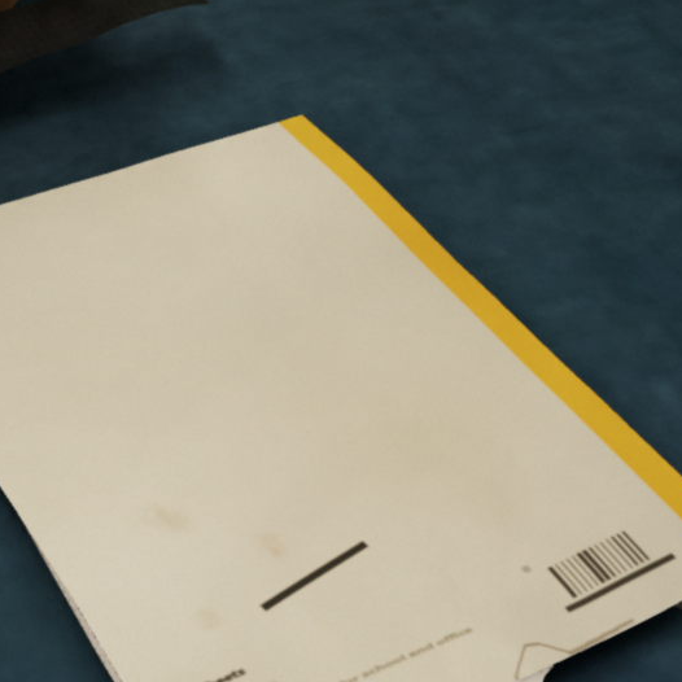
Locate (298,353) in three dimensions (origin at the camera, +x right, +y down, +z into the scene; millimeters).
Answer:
(-11, 3, 390)

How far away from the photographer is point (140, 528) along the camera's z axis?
1.108 feet

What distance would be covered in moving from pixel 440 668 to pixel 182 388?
10.3 centimetres

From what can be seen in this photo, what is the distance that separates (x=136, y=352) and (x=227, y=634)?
0.314 feet

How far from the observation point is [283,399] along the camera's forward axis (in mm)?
376

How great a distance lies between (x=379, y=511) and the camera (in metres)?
0.349

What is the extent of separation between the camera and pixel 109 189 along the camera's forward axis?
441mm

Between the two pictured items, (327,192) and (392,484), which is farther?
(327,192)

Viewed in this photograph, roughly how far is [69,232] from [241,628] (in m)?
0.150

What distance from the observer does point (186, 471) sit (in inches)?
13.92

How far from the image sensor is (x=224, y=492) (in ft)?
1.146

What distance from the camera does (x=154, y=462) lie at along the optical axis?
1.165 ft

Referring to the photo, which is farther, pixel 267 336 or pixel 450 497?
pixel 267 336

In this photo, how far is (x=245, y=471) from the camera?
0.355m

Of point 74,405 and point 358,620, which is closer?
point 358,620

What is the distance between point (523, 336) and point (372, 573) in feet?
0.314

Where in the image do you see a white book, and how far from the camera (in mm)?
[219, 540], 337 mm

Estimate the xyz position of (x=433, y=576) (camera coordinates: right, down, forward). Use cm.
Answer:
(2.1, 5.3, 33.6)
